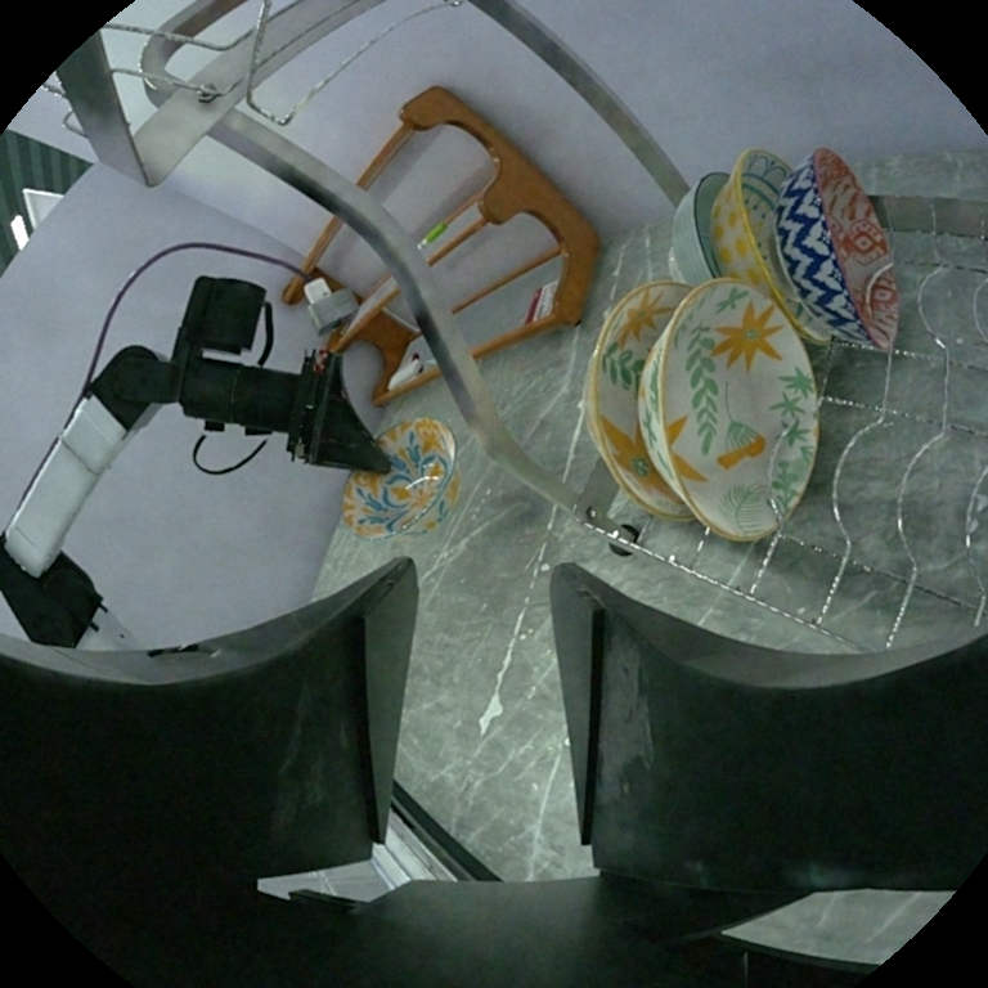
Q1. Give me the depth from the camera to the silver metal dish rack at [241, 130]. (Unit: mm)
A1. About 102 mm.

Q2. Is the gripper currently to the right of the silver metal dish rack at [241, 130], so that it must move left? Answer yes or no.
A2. Yes.

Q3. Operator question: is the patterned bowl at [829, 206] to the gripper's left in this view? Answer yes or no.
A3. No.

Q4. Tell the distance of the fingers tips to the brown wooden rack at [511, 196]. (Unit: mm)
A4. About 440 mm.

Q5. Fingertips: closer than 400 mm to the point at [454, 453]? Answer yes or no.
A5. Yes.

